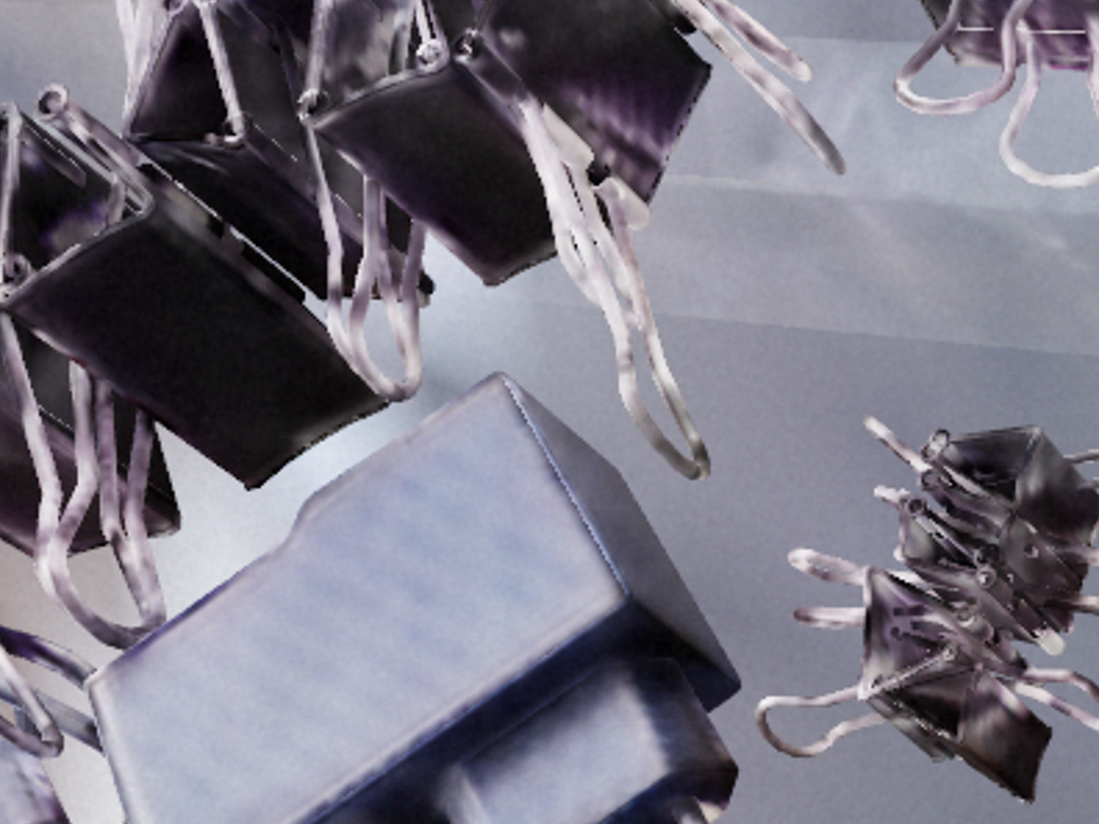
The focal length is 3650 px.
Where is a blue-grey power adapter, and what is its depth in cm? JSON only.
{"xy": [362, 650], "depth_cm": 42.0}
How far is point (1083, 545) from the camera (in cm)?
40.3
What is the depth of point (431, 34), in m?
0.429
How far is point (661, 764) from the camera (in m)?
0.406
